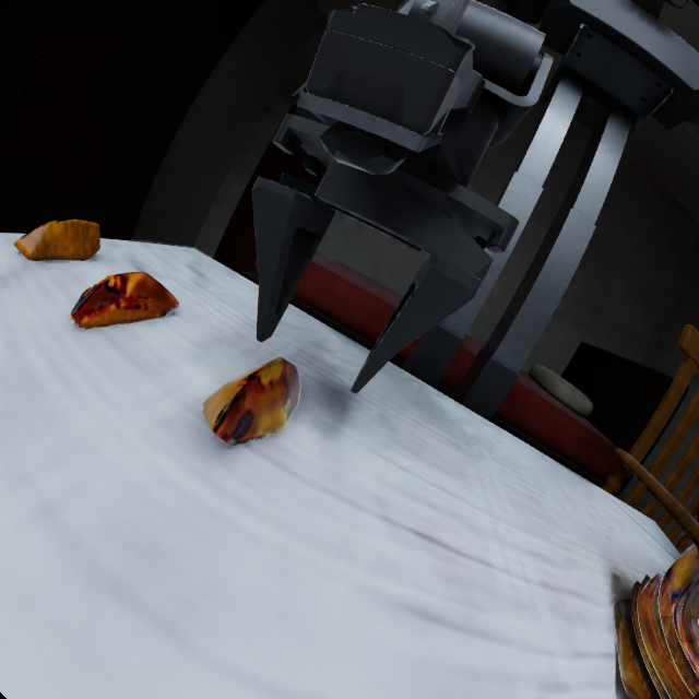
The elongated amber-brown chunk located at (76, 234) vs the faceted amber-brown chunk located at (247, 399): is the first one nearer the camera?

no

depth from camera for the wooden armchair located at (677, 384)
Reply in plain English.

60.7 cm from the camera.

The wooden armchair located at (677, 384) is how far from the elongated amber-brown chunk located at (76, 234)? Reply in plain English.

About 120.6 cm, straight-line.

